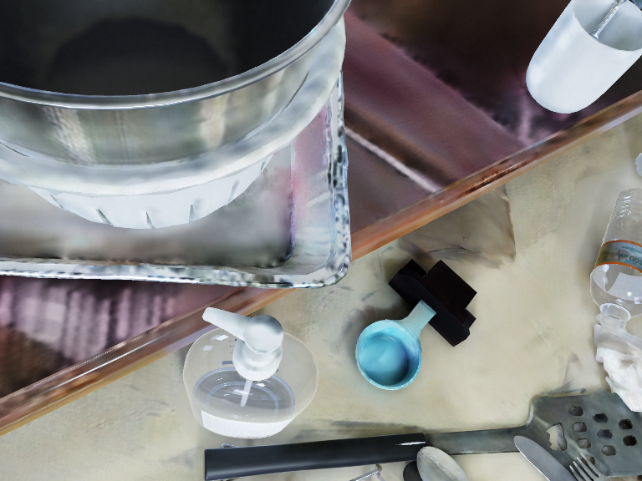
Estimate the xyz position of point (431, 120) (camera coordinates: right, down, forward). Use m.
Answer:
(0.111, -0.120, 0.531)

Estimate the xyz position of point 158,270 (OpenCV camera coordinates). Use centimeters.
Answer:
(-10.9, 2.0, 35.4)

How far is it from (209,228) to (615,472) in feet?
1.618

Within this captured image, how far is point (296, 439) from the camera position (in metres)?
0.530

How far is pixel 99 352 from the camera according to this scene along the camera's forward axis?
0.381 m

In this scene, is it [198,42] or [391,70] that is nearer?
[198,42]

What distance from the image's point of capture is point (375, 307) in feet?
1.987

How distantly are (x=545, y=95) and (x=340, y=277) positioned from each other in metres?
0.325

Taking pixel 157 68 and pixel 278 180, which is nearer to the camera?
pixel 157 68

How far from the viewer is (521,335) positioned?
623 millimetres

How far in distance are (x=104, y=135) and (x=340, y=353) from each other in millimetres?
395

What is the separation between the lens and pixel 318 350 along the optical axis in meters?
0.573

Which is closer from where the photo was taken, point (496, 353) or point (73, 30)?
point (73, 30)

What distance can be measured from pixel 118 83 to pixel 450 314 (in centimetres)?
39.2

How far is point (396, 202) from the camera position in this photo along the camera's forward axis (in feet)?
1.579

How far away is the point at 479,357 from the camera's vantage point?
60.2 centimetres

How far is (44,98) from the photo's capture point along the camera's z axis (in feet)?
0.671
